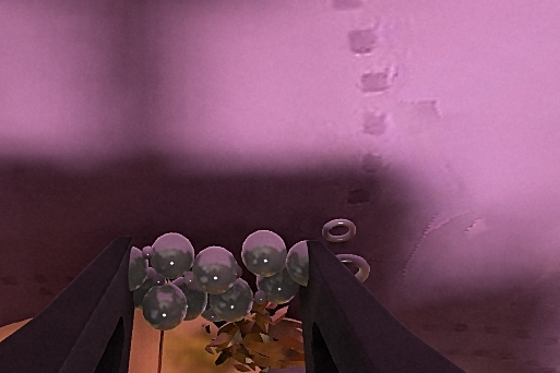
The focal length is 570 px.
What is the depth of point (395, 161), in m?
0.102
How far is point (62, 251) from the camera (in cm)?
12.2
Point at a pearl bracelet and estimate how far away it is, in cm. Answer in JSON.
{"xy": [171, 305], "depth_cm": 10.1}
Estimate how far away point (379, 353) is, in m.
0.067
